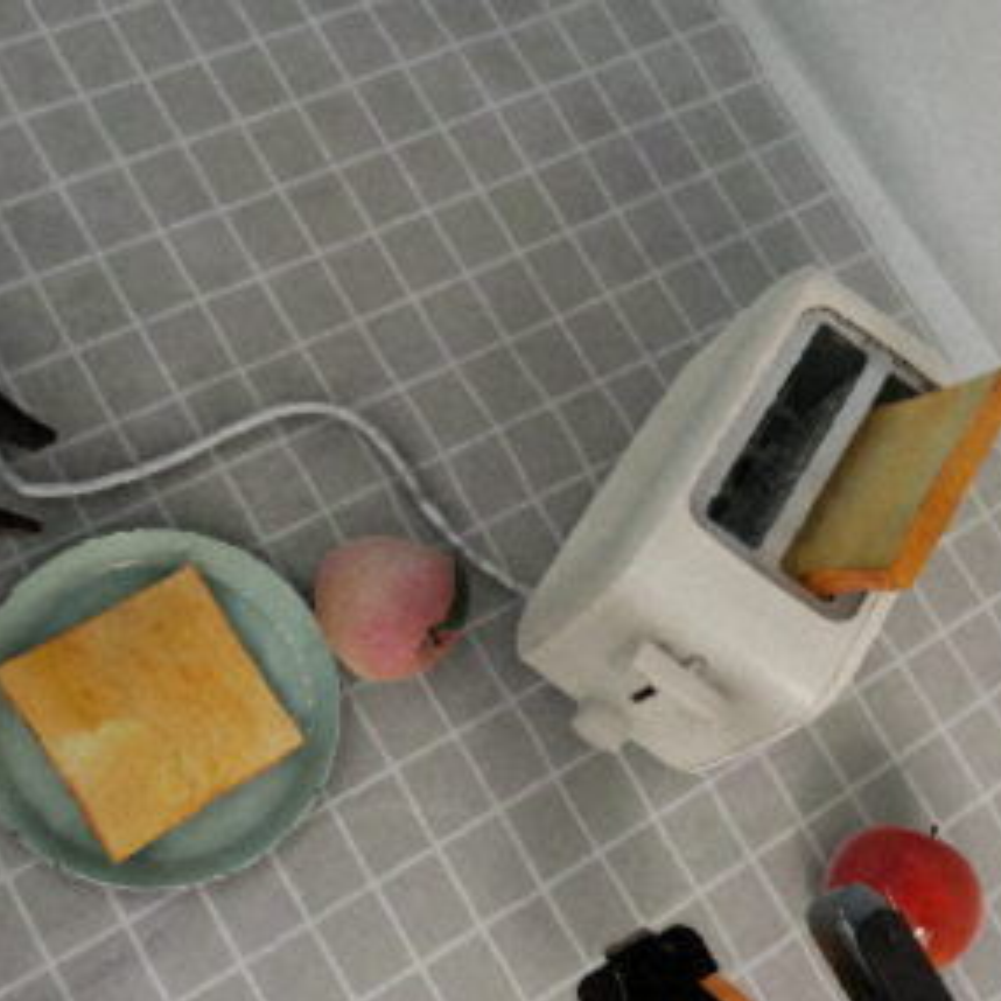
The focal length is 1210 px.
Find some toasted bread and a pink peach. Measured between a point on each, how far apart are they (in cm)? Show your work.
Toasted bread: at (152, 694), depth ≈ 60.7 cm
Pink peach: at (414, 621), depth ≈ 59.7 cm
Gap in the image plane ≈ 13.7 cm
Depth gap = 60.7 - 59.7 = 1.0 cm
Straight-line distance = √(gap in the image plane² + depth gap²) = √(13.7² + 1.0²) = 13.7 cm
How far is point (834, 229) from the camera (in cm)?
81.4
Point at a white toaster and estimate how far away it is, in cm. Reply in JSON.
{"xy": [677, 551], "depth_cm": 53.5}
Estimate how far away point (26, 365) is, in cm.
65.8
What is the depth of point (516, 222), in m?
0.756
